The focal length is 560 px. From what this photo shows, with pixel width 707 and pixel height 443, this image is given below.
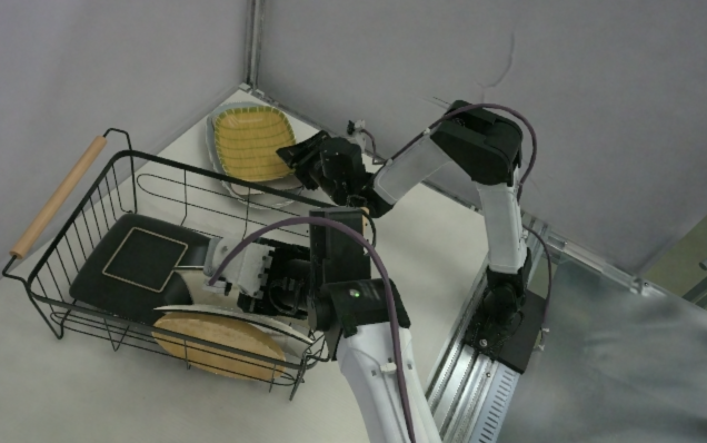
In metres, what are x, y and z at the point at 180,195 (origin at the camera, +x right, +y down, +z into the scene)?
(-0.349, -0.053, 1.132)

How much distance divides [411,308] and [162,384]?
18.13 inches

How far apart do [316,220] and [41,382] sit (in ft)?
1.964

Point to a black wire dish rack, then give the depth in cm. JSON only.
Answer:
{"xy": [65, 187], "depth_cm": 84.0}

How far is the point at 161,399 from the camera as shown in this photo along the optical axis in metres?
0.874

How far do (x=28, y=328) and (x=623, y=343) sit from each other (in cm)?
108.0

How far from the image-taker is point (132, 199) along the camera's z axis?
1102 mm

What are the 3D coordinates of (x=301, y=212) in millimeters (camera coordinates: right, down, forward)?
(-108, -20, 1167)

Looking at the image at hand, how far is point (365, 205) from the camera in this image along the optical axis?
0.945 metres

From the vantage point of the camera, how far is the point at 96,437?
2.694 feet

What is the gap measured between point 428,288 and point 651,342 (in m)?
0.465

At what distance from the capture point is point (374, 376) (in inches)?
18.41

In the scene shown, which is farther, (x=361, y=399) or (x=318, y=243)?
(x=318, y=243)

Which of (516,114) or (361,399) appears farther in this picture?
(516,114)

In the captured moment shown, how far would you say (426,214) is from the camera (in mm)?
1232

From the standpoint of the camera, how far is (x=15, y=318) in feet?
2.980

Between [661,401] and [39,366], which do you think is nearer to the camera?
[39,366]

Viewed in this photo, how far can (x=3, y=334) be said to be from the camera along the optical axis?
2.917ft
